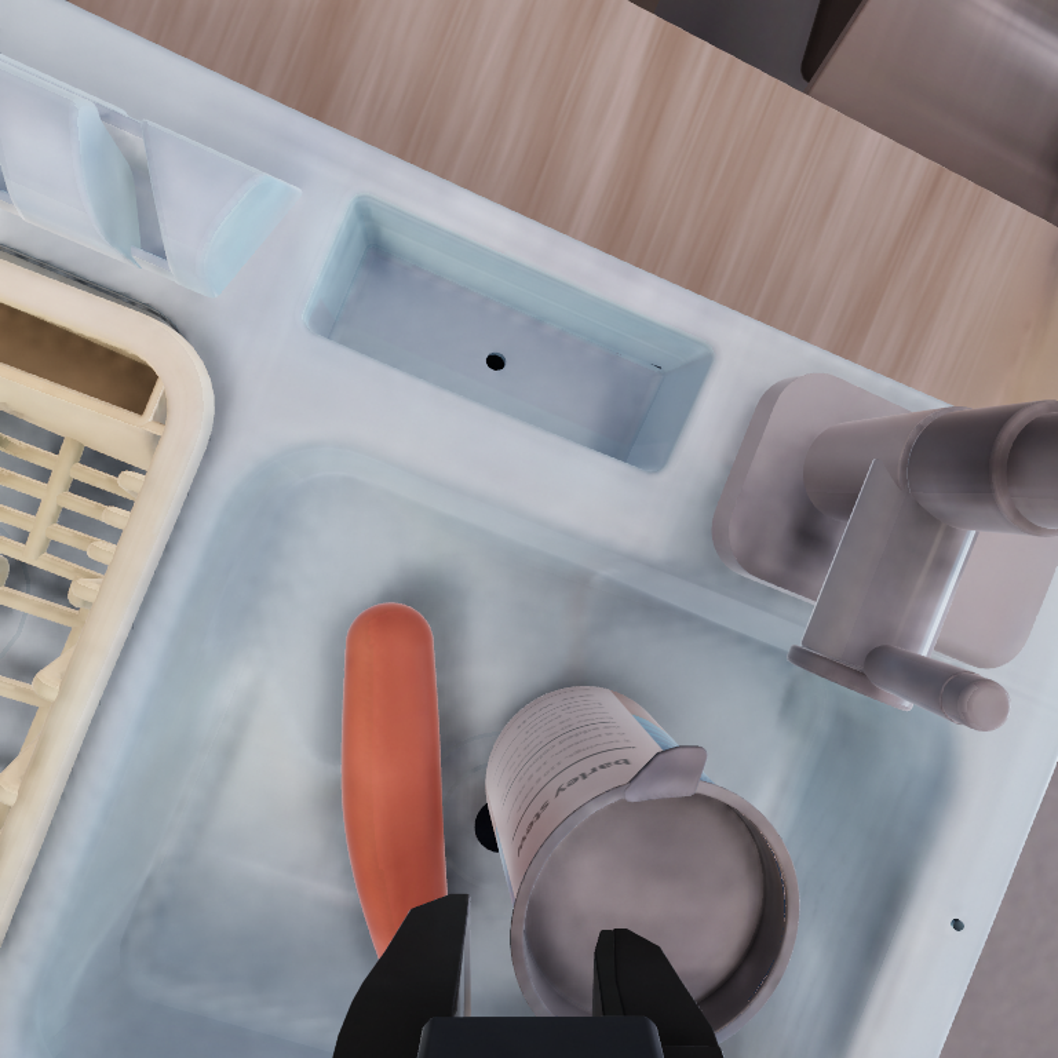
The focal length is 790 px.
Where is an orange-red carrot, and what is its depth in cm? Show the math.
Location: (402, 671)
Edges: (341, 782), (440, 777)
Size in the image = √((440 - 341)² + (782 - 777)²) = 99 px
True size ≈ 2.8 cm
Distance = focal length × true size / size in the image = 790 × 2.8 / 99 = 22.3 cm
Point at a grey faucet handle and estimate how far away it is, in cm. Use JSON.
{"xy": [920, 677], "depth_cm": 13.0}
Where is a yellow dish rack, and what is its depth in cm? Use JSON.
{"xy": [116, 400], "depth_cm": 20.7}
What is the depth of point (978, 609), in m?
0.199
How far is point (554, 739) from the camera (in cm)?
21.3
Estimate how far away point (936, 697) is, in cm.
12.4
